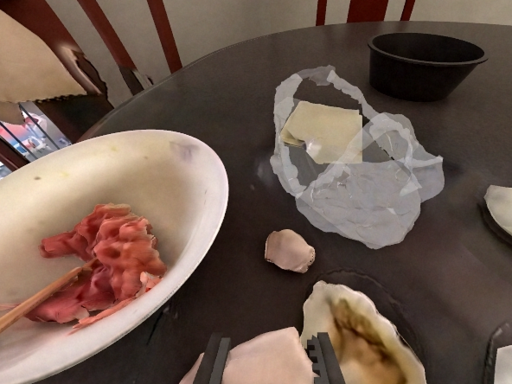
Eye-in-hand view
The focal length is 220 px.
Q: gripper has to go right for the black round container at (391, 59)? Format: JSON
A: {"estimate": true}
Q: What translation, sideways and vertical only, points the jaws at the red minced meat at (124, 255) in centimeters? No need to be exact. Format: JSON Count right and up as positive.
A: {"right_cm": -10, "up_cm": 0}
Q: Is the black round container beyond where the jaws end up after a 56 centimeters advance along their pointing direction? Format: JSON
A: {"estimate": false}
